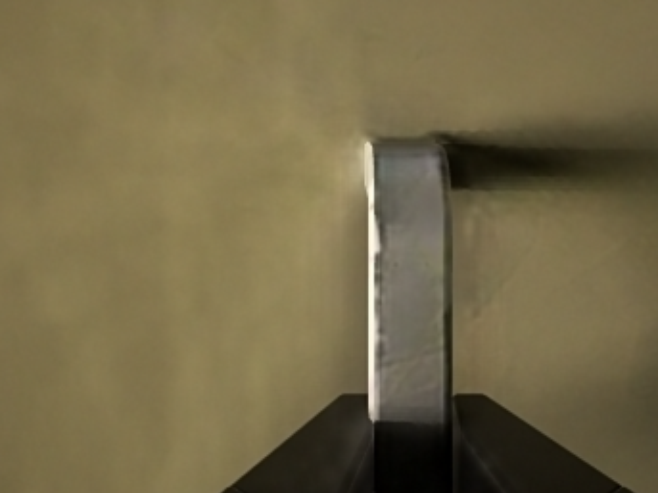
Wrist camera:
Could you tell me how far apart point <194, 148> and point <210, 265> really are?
0.016 m
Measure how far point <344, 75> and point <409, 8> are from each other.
0.012 m
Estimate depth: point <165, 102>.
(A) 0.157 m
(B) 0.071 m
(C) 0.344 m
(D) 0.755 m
(A)
